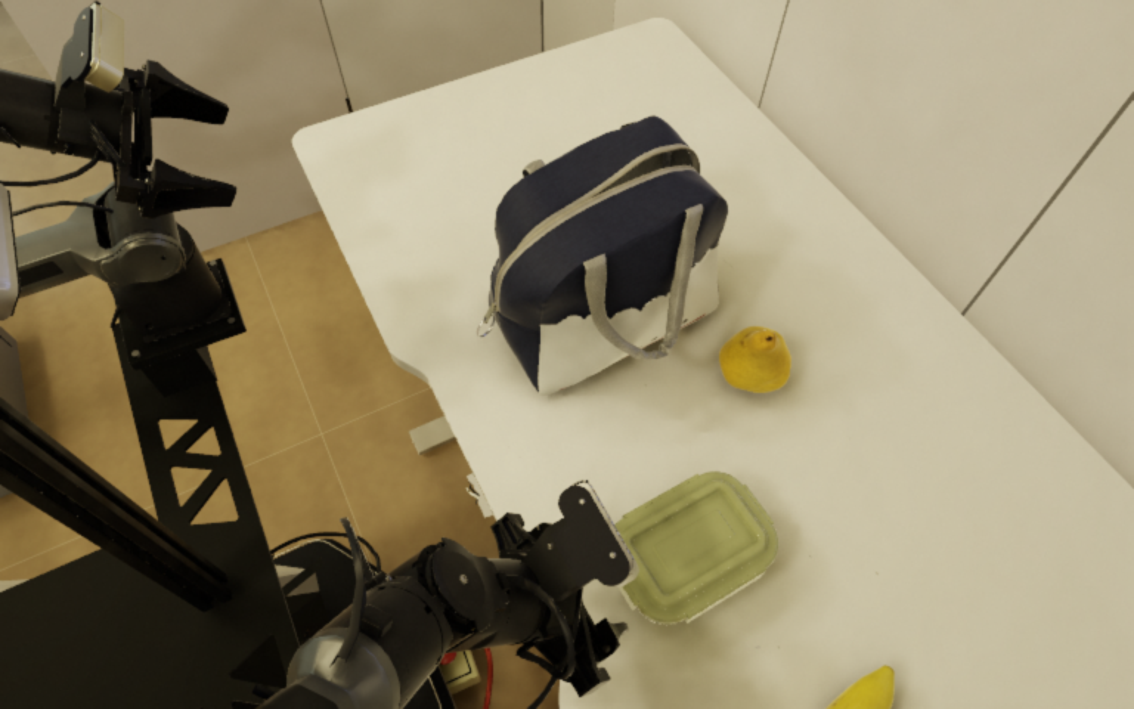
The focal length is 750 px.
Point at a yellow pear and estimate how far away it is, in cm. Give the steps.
Position in the image: (739, 359)
Endpoints: (719, 359), (791, 359)
Size in the image = 791 − 719 = 72 px
Actual size ≈ 7.2 cm
Depth = focal length × actual size ÷ size in the image = 750 × 7.2 ÷ 72 = 75.0 cm
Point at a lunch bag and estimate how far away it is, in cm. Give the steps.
Position in the image: (591, 288)
Endpoints: (488, 302), (727, 207)
Size in the image = √((727 − 488)² + (302 − 207)²) = 257 px
Actual size ≈ 24.3 cm
Depth = focal length × actual size ÷ size in the image = 750 × 24.3 ÷ 257 = 70.9 cm
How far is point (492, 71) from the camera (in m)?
1.09
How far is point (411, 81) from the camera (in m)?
1.77
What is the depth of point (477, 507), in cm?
153.1
